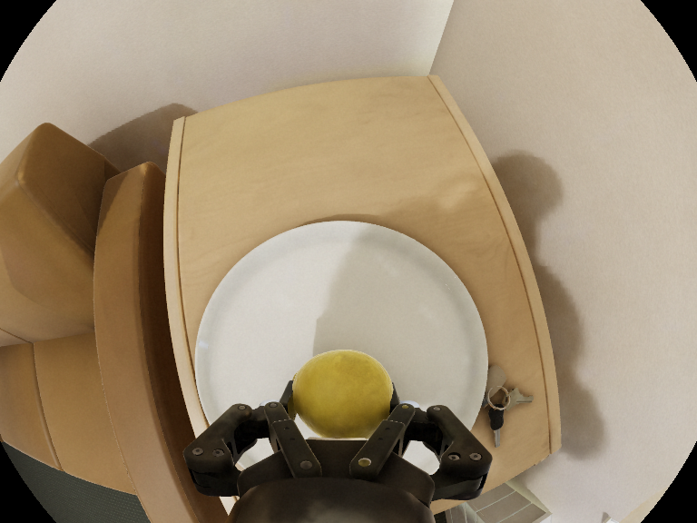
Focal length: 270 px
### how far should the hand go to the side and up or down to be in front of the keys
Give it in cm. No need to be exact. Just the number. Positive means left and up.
(-18, -4)

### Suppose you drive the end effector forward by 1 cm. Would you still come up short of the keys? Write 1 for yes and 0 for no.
1

